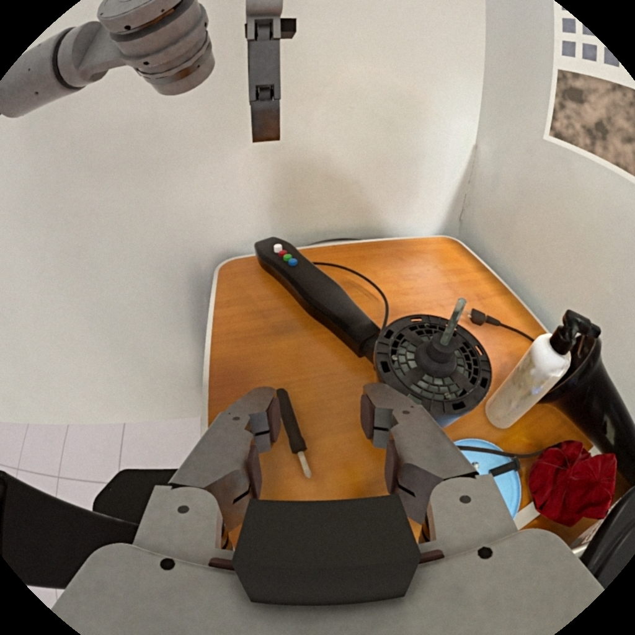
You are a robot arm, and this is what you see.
Give me the depth of the white spray bottle at (530, 372). (Unit: millimeters) Write numbers in words.
Two hundred twelve millimetres.

Which is the more faraway one, pixel (305, 567) or pixel (438, 334)?
Pixel (438, 334).

nearer the camera? pixel (421, 490) or the black fan motor assembly at (427, 373)
Pixel (421, 490).

Does the red cloth at (575, 477) lie farther from the camera than pixel (488, 574)?
Yes.

Tell me which of pixel (512, 512) and pixel (199, 40) is more distant from the lens.
Pixel (512, 512).

Quick check: how far is the black handled screwdriver at (286, 411) from the red cloth at (575, 477)? (Unit: millimeters) Write numbers in words.
Three hundred fifty-eight millimetres.

